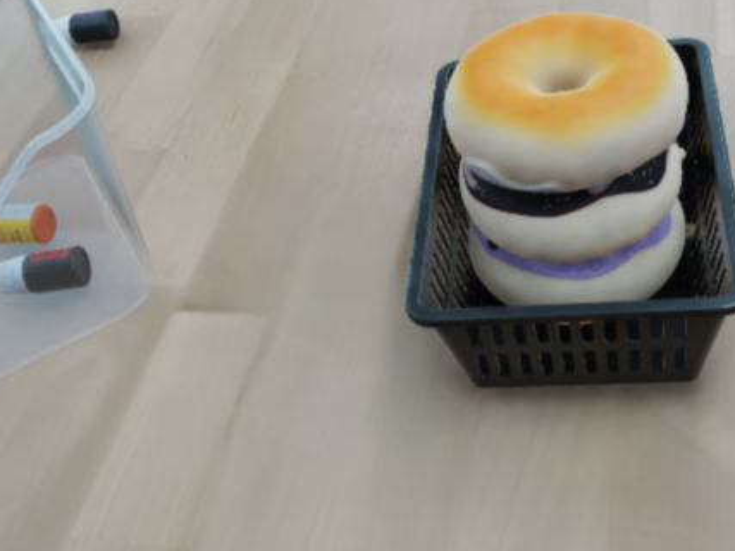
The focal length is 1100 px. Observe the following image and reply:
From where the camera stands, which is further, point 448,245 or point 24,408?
point 24,408

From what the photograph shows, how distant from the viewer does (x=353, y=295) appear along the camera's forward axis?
45.8cm

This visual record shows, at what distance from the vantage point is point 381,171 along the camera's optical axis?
0.514m

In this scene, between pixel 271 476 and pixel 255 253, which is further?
pixel 255 253

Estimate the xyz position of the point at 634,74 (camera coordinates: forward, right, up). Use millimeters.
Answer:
(361, 88, 66)

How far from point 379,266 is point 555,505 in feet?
0.461

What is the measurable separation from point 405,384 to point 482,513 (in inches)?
2.57

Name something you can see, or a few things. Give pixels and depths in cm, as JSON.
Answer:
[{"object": "orange-topped donut", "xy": [584, 80], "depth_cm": 38.4}, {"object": "purple-labeled food color bottle", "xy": [80, 24], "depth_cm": 64.6}]

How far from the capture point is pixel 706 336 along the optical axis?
36.3cm

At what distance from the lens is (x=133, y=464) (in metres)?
0.416

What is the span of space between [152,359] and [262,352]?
4.8 centimetres

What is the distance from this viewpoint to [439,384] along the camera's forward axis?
0.414 meters

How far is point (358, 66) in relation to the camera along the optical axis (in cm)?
58.3

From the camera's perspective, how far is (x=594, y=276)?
395 millimetres

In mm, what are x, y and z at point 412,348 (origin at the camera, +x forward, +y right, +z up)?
(430, 17, -29)

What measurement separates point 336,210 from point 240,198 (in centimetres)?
5.1

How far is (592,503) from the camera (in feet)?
1.197

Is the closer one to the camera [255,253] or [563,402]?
[563,402]
